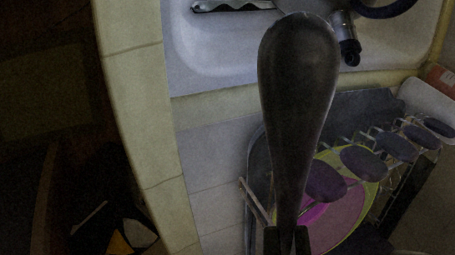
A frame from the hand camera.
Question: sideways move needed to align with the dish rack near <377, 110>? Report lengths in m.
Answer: Right by 0.174 metres

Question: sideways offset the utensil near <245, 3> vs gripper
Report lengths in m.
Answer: Left by 0.038 metres

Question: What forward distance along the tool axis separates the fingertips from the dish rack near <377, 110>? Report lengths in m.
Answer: Roughly 0.278 metres

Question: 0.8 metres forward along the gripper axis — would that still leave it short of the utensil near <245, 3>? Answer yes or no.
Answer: No

